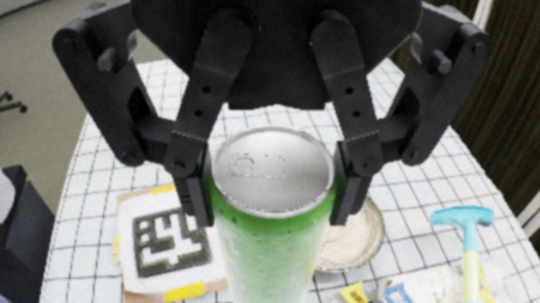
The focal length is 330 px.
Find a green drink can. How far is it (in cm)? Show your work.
Pixel: (281, 248)
Edges: (216, 225), (326, 225)
Apparent size = 326 - 216 = 110 px
Actual size ≈ 4.9 cm
Distance from the camera = focal length · actual size / apparent size = 330 · 4.9 / 110 = 14.7 cm
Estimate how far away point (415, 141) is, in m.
0.110
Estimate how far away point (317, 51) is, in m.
0.077
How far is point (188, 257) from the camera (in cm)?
38.6
